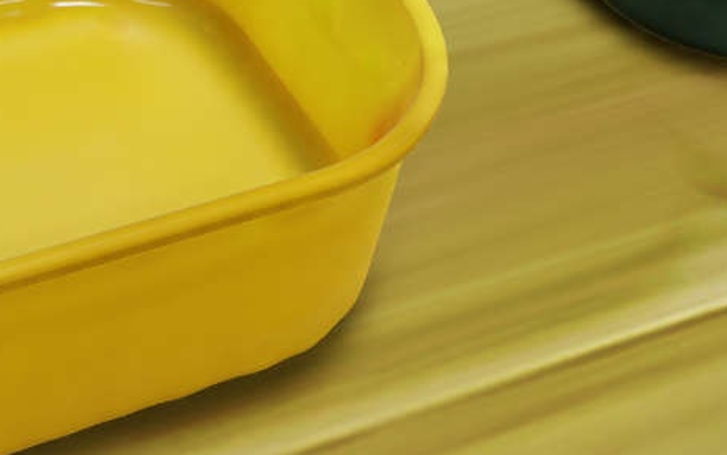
Seen from the camera, the surface at (x=32, y=71) lies at a depth of 32.9 centimetres.
The surface at (x=77, y=74) sits 33.2 centimetres from the camera.
The surface at (x=365, y=104) lies at roughly 30.1 centimetres from the camera.
Measured from the camera, the farther of the surface at (x=280, y=288) and the surface at (x=318, y=84) is the surface at (x=318, y=84).
The distance from the camera to the surface at (x=290, y=14) is 31.9 centimetres.
